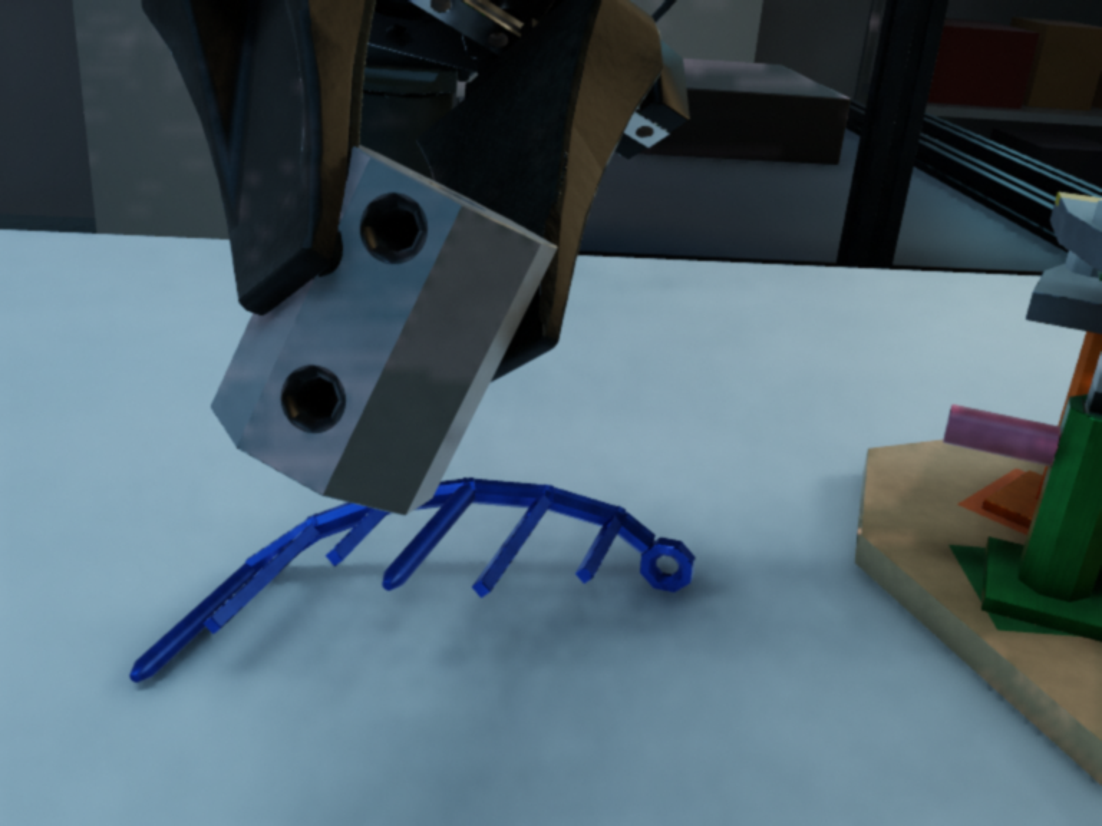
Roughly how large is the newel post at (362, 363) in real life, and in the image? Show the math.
Physical size ≈ 5.1 cm
Endpoints: (302, 485), (450, 189)
Size in pixels = √((450 − 302)² + (485 − 189)²) = 331 px
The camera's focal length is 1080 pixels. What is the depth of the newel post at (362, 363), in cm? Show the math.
Distance = focal length × physical size / size in pixels = 1080 × 5.1 / 331 = 16.6 cm
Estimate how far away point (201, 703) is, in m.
0.28
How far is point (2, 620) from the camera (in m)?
0.30
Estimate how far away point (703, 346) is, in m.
0.53
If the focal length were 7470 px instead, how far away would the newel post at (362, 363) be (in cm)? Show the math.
Distance = focal length × physical size / size in pixels = 7470 × 5.1 / 331 = 115.1 cm
